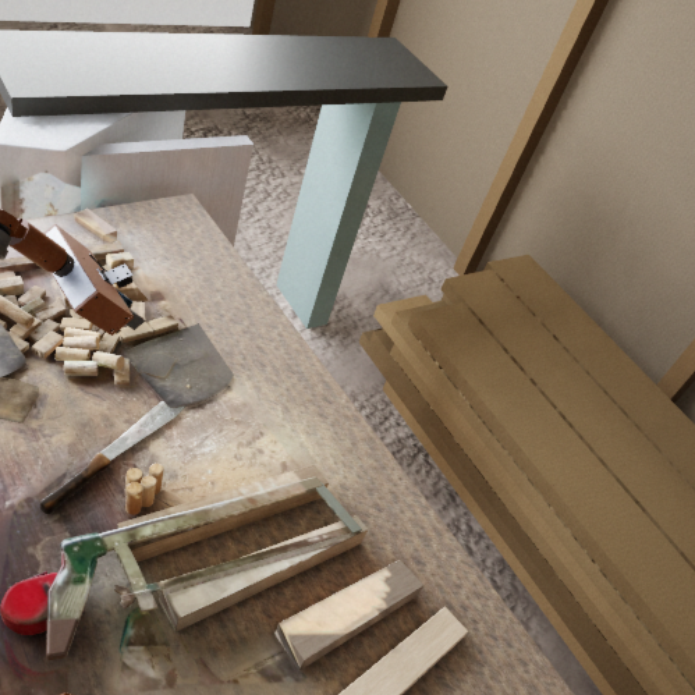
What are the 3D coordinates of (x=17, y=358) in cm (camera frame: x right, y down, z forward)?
(-50.2, 1.7, 115.0)

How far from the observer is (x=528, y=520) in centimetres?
191.3

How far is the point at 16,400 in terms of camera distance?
3.630ft

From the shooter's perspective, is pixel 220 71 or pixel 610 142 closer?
pixel 220 71

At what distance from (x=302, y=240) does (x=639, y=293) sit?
41.58 inches

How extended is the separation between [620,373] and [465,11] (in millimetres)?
1404

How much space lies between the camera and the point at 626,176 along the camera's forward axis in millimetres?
2271

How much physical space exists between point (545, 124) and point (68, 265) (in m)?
1.856

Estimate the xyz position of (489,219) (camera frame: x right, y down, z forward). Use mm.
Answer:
(510, -459, 2703)

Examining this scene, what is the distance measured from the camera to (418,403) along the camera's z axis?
220.8 cm

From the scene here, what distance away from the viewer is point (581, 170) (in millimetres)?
2403

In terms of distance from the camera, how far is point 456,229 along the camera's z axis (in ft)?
9.680

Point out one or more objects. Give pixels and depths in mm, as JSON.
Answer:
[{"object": "pale wooden bar", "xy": [433, 642], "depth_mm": 987}, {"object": "dark grey sheet", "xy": [177, 379], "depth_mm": 1213}, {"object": "long square beam", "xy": [142, 550], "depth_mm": 964}, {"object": "hacksaw", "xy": [60, 602], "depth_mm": 875}, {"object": "wooden plank", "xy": [216, 598], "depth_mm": 931}]

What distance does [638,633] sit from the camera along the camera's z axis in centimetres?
167.3

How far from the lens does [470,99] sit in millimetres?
2749

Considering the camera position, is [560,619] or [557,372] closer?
[560,619]

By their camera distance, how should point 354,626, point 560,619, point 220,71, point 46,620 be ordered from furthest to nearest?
point 560,619
point 220,71
point 354,626
point 46,620

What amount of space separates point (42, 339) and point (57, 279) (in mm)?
154
